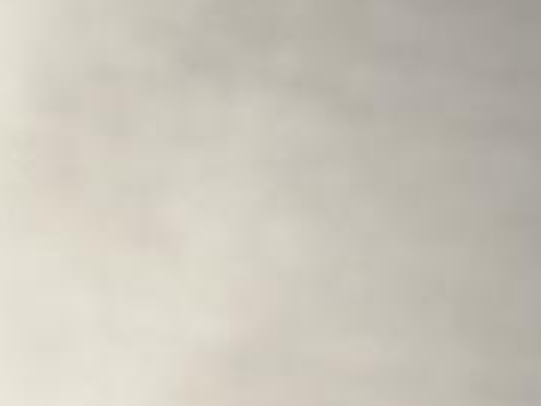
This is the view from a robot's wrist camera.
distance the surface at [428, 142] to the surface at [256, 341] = 4.6 cm
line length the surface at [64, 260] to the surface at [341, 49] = 5.7 cm
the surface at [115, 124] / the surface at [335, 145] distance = 3.4 cm
